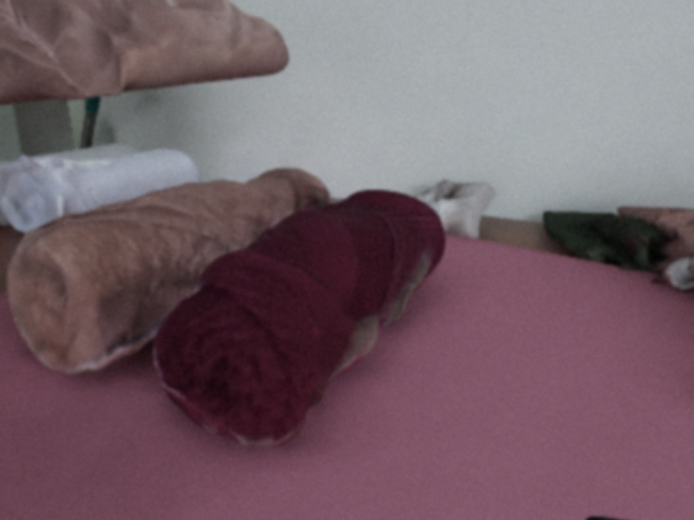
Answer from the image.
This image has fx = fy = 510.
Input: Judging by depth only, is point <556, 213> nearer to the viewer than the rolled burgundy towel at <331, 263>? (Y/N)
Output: N
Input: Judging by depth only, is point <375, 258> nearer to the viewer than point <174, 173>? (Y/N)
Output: Y
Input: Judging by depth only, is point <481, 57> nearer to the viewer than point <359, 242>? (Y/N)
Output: N
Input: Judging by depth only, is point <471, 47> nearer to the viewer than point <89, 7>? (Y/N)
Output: N
